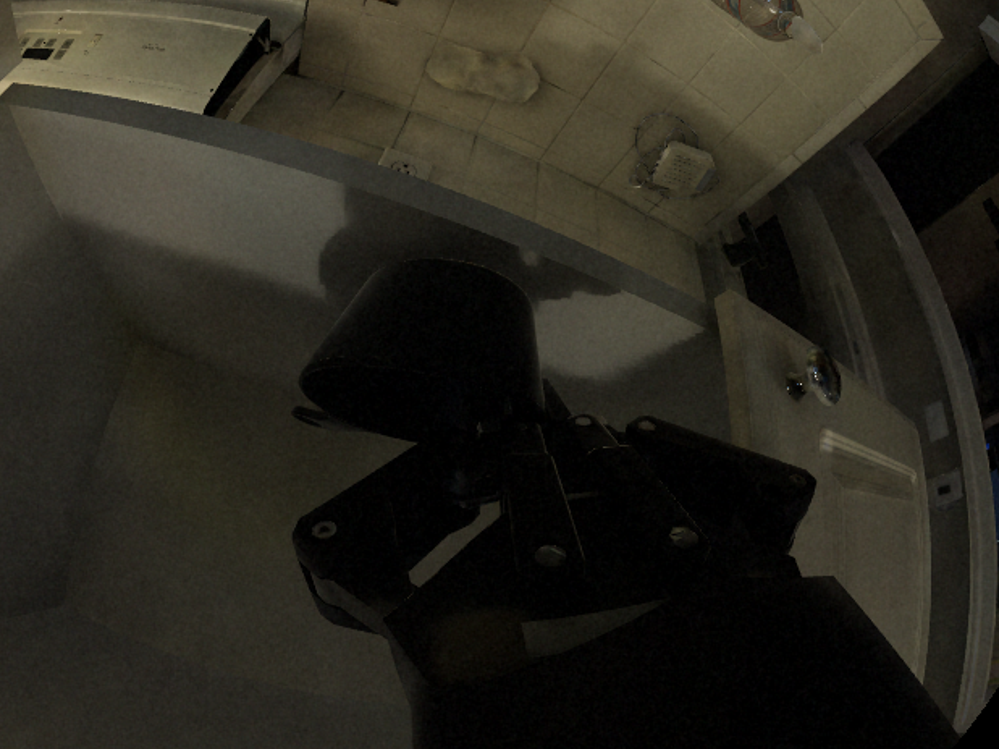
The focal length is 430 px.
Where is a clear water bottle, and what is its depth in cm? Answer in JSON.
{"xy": [776, 4], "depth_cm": 23.6}
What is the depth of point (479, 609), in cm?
6.4
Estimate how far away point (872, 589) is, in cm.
14.4
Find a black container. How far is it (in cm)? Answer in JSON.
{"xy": [379, 356], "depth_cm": 11.9}
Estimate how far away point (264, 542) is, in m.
0.313
